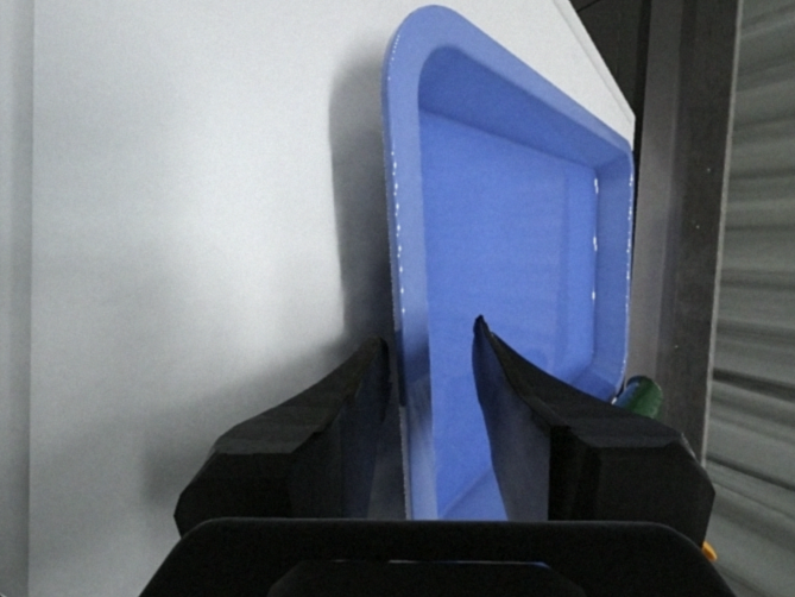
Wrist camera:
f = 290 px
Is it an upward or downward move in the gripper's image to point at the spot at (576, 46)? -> Up, in its own frame.
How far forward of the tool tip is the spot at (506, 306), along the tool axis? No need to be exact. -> Estimated 8 cm.
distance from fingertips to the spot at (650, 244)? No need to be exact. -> approx 45 cm
